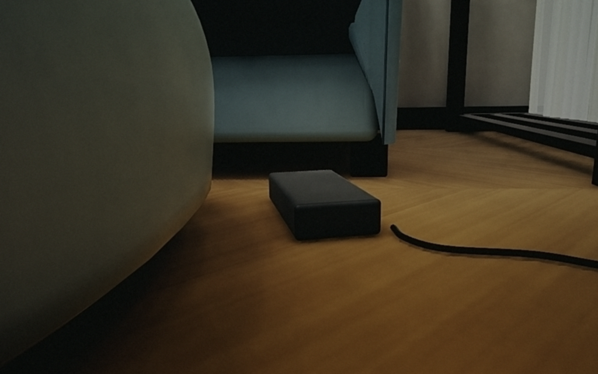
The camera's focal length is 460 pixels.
the point at (2, 103) distance from the power brick near (303, 214): 0.263 m
the point at (351, 107) depth estimate: 0.581 m
the power brick near (303, 214) depth value: 0.362 m
range the point at (188, 149) to the point at (498, 144): 0.856 m
the point at (351, 107) / the point at (560, 283) distance: 0.351 m
the point at (560, 283) vs the point at (188, 149) closest: The point at (188, 149)
depth to the point at (498, 144): 0.952 m
